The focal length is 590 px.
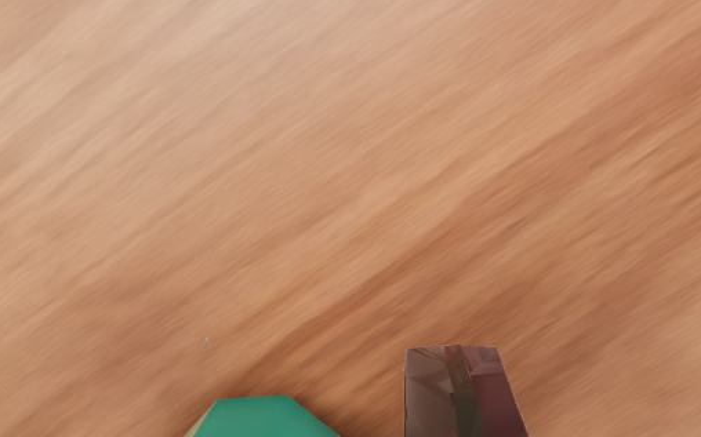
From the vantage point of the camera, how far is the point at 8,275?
0.13m

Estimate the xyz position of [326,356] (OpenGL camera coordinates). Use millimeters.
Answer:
(-5, -30, -129)

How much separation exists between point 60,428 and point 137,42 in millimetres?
86

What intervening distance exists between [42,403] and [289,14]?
100 millimetres

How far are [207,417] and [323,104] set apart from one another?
0.226ft

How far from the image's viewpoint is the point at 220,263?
0.13 m

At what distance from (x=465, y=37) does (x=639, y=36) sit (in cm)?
3.4

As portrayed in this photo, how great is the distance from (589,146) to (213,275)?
0.08m

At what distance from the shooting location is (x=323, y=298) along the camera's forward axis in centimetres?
12.6

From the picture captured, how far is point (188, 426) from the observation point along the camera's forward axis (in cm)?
13.4

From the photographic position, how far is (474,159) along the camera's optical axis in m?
0.12

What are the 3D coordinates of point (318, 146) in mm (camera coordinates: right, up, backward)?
(-6, 14, -121)

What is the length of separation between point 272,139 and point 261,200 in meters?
0.01

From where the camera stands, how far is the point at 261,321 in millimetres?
128

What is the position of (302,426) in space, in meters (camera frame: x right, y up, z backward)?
(-0.010, -0.044, -0.123)

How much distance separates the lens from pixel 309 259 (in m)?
0.12

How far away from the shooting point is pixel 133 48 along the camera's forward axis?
12.1 cm

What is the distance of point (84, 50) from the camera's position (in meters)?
0.12
